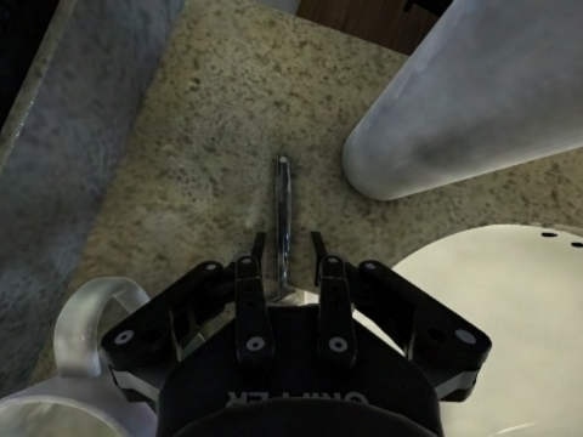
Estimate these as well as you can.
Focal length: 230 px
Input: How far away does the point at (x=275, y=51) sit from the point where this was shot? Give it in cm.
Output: around 21.2cm
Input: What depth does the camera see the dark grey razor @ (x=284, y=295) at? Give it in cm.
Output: around 18.8cm
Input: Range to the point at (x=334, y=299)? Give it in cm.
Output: around 9.3cm
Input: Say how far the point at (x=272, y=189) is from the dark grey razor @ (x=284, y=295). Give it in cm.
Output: around 8.9cm
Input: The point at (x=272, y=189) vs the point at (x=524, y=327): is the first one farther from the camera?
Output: no
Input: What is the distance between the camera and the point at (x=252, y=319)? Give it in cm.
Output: around 8.1cm
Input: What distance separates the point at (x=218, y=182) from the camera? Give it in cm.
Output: around 20.0cm
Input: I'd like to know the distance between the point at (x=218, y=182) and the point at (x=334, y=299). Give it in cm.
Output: around 14.8cm
